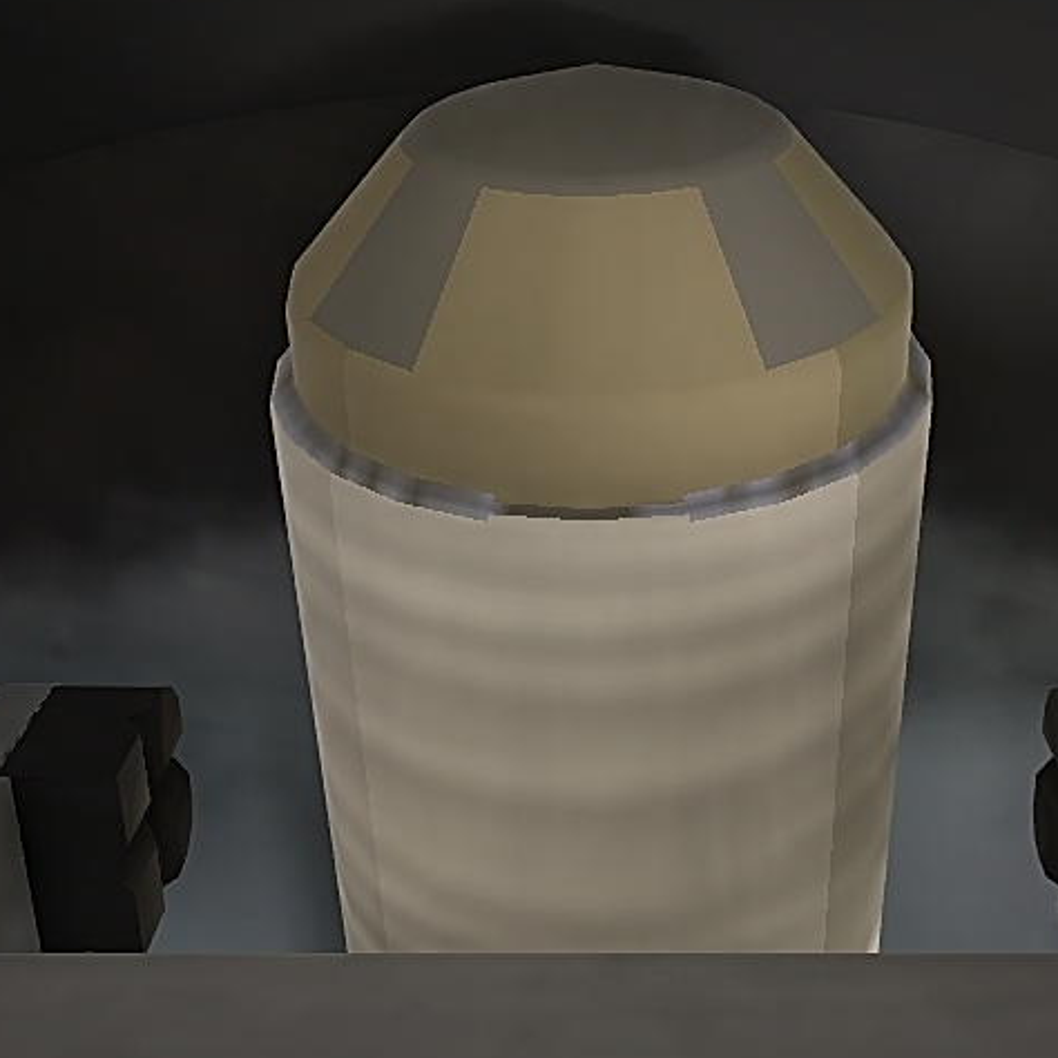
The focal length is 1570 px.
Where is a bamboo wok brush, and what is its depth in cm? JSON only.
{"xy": [541, 483], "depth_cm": 9.9}
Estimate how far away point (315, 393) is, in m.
0.108
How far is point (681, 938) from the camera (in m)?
0.117
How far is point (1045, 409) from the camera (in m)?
0.145
